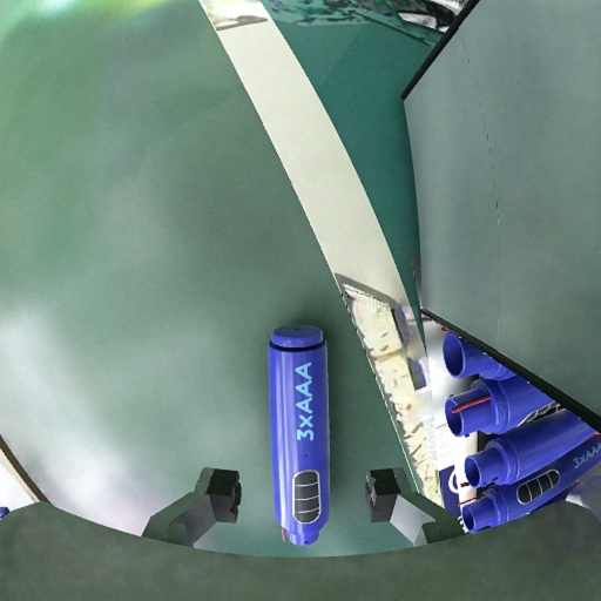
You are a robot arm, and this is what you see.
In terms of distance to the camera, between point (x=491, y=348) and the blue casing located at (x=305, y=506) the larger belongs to the blue casing located at (x=305, y=506).
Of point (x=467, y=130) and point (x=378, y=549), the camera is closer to point (x=467, y=130).
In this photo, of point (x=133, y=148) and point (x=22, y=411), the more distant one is point (x=22, y=411).
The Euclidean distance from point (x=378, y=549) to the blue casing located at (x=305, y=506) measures 6.2 inches.
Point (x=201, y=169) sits 6.5 inches from the camera.
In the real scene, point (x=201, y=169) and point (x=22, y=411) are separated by 11.4 inches, point to point.
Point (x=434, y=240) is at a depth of 5.4 inches.
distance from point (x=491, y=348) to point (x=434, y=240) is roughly 2.5 inches
